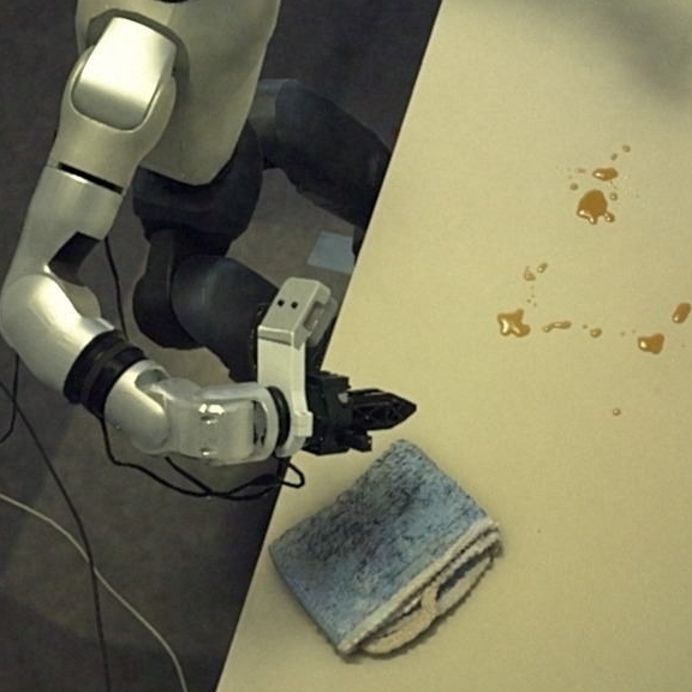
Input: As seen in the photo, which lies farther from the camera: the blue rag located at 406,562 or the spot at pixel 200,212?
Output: spot at pixel 200,212
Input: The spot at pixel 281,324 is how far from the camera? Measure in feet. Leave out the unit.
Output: 4.2
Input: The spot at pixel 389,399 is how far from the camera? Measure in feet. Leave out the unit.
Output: 4.4
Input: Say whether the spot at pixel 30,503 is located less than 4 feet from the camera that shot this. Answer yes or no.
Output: No.
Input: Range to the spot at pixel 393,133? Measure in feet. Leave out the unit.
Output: 8.3
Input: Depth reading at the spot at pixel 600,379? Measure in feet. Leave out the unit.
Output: 4.9
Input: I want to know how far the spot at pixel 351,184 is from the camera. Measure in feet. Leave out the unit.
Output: 6.0
